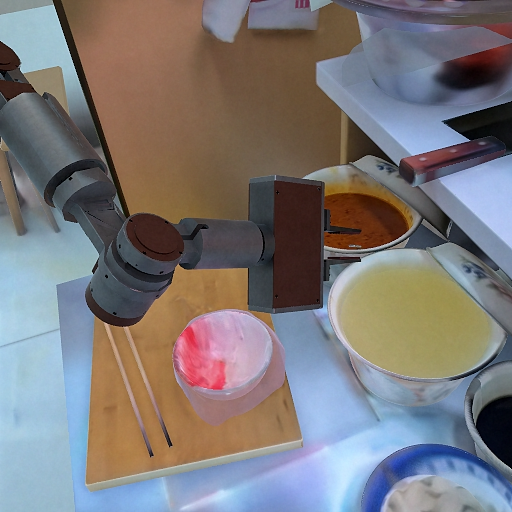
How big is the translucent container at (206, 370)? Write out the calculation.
True span ≈ 14.3 cm
Edge pixels: (182, 388), (274, 332)
Apparent span = √((274 − 182)² + (388 − 332)²) = 108 px
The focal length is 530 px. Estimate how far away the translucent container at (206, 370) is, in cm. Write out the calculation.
Depth = focal length × true span ÷ apparent span = 530 × 14.3 ÷ 108 = 70.2 cm
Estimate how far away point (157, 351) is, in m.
0.795
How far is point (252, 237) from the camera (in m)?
0.550
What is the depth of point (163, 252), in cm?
48.2
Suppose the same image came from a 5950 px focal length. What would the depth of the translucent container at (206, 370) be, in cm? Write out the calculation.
Depth = focal length × true span ÷ apparent span = 5950 × 14.3 ÷ 108 = 787.8 cm
